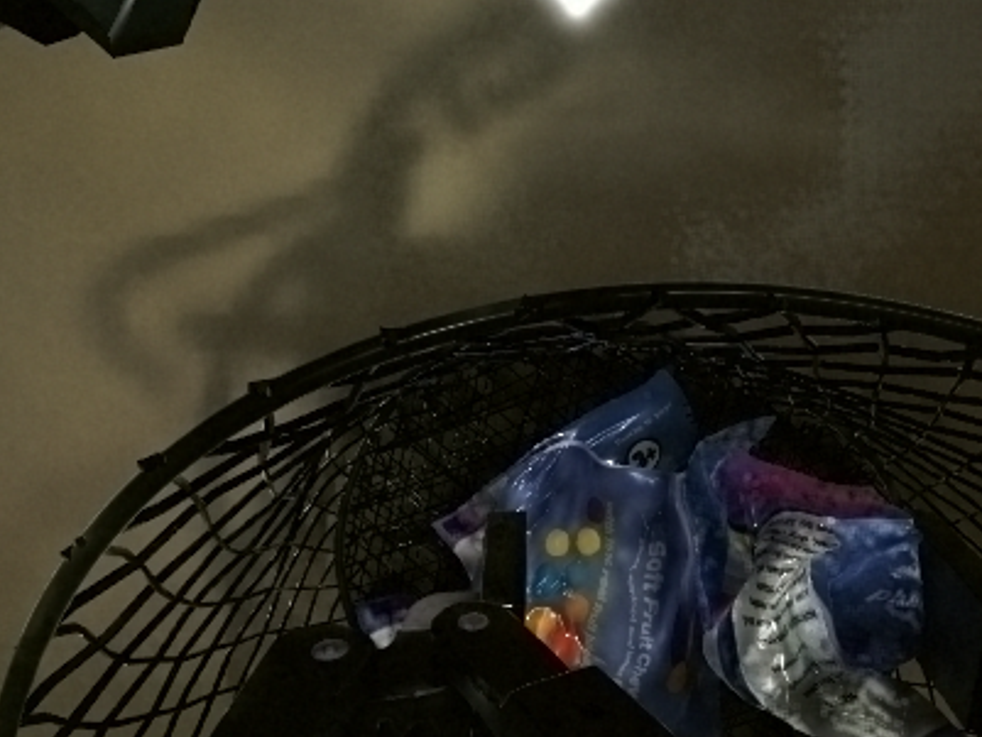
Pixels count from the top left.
if the hand moves 7 cm straight ahead, does it still fall short of the spot at pixel (402, 610) Answer: no
Is the spot at pixel (405, 576) less than 20 cm from where the fingers end? Answer: yes
Find the gripper displacement, left-right and up-down in the camera view, that aligns it with the spot at pixel (402, 610). (Unit: cm) Roughly is fine. Use signs: + is right and up. Answer: [-7, -4]
